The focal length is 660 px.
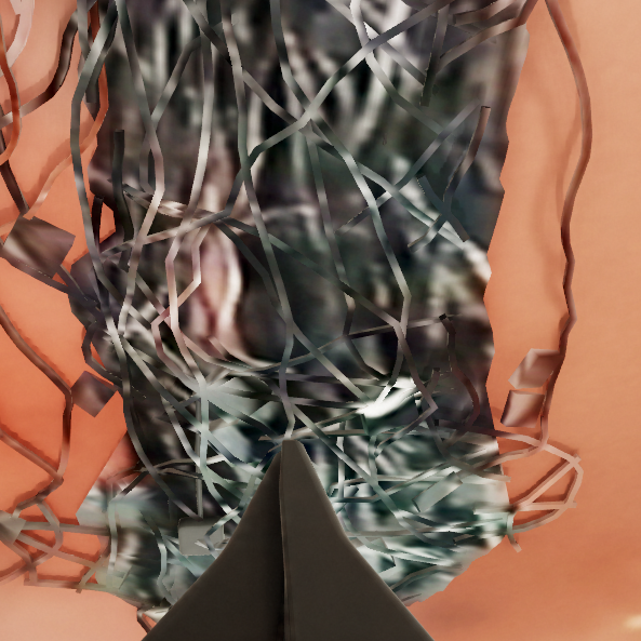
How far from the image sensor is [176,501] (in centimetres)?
15.1

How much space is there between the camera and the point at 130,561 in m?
0.166

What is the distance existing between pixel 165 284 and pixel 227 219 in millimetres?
23

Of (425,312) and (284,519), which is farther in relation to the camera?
(425,312)

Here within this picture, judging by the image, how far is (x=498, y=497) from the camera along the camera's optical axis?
0.555 ft

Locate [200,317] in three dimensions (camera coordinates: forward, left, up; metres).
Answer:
(0.129, 0.024, 0.001)

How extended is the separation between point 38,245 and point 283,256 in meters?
0.044

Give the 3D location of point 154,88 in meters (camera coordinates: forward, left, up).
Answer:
(0.107, 0.027, 0.038)

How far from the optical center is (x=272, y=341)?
13.2cm

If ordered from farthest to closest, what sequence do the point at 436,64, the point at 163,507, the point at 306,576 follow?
the point at 163,507, the point at 436,64, the point at 306,576

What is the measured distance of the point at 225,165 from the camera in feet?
0.370

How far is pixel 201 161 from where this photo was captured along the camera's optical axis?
0.105 metres

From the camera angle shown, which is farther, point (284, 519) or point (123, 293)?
point (123, 293)

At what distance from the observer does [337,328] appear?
13.1 centimetres

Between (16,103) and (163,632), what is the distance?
3.32 inches

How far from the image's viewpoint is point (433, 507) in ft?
0.544

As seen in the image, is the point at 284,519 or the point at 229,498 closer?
the point at 284,519

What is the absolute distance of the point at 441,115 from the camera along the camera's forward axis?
0.362ft

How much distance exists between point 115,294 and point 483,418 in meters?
0.086

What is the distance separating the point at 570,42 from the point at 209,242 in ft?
0.225

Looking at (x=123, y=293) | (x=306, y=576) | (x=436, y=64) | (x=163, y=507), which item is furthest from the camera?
(x=163, y=507)

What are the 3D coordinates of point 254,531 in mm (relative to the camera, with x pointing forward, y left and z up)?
(83, 8, -27)

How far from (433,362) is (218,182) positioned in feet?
0.191
